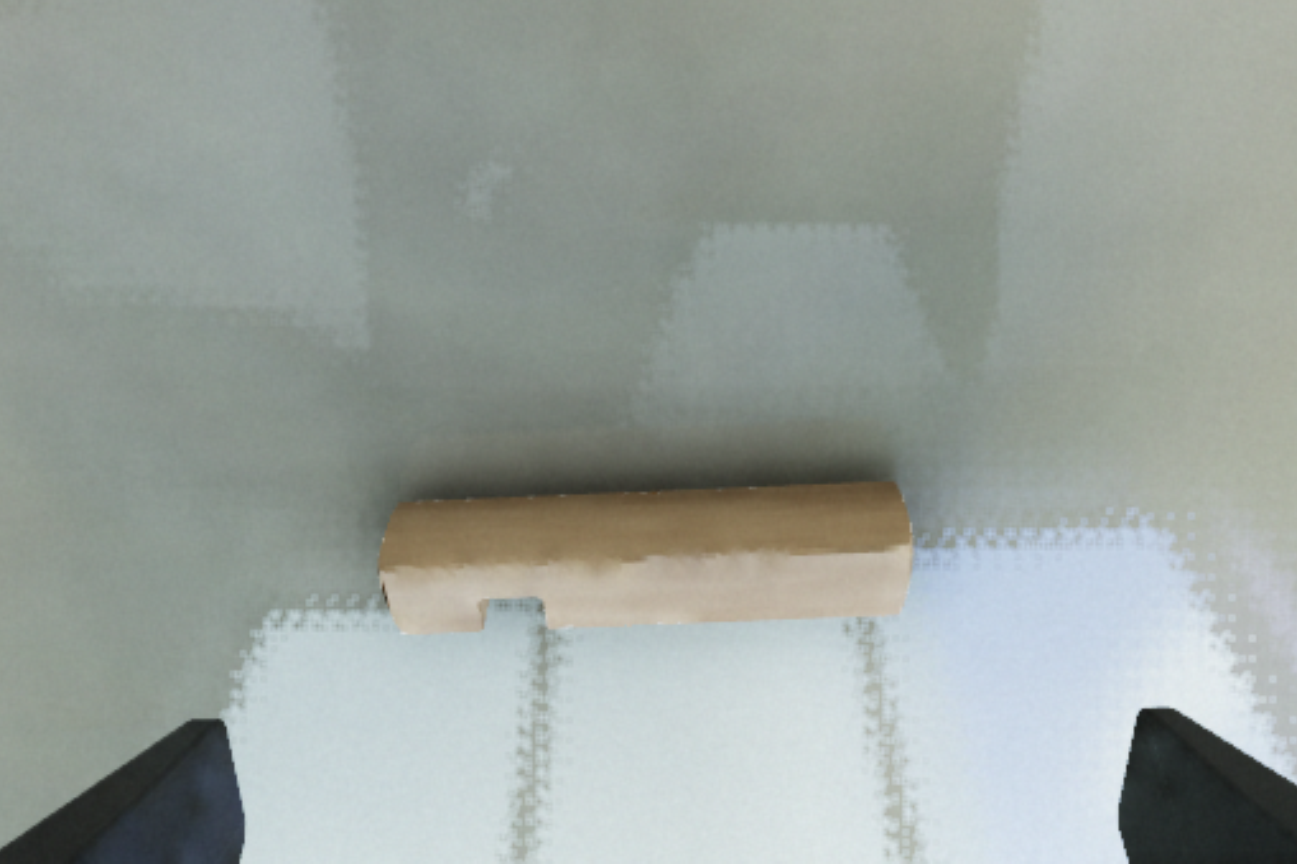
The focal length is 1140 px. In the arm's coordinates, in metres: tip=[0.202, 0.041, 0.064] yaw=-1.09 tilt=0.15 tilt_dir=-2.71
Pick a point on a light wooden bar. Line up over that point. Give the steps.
Light wooden bar: pixel (870, 569)
Going straight down, the gripper lands at: (682, 583)
Offset right in the image ≈ 0.021 m
Offset up in the image ≈ 0.003 m
Image right, in the arm's axes = (cos(yaw), sin(yaw)) = (cos(-1.09), sin(-1.09)) = (0.462, -0.887)
Image up, in the arm's axes = (-sin(yaw), cos(yaw)) = (0.887, 0.462)
Move = offset right × image right + offset up × image up = 0.021 × (0.462, -0.887) + 0.003 × (0.887, 0.462) = (0.012, -0.017) m
Goal = tip + move = (0.202, 0.041) + (0.012, -0.017) = (0.214, 0.024) m
Distance to move = √(0.012² + (-0.017)²) = 0.021 m
Already lined up (within 0.02 m)? 0.021 ≥ 0.02, so no
